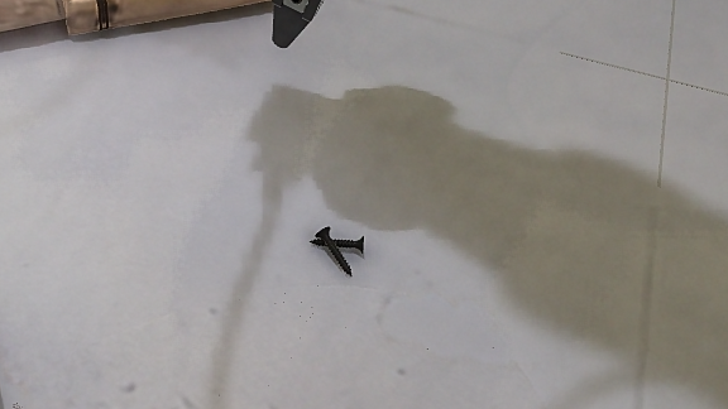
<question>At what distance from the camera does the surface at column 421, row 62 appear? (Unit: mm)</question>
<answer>563mm</answer>
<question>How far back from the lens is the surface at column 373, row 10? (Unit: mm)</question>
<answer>586mm</answer>
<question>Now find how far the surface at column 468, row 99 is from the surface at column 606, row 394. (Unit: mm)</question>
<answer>170mm</answer>
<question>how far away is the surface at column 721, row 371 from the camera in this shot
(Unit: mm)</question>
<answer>464mm</answer>
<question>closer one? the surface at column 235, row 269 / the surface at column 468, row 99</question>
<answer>the surface at column 235, row 269</answer>
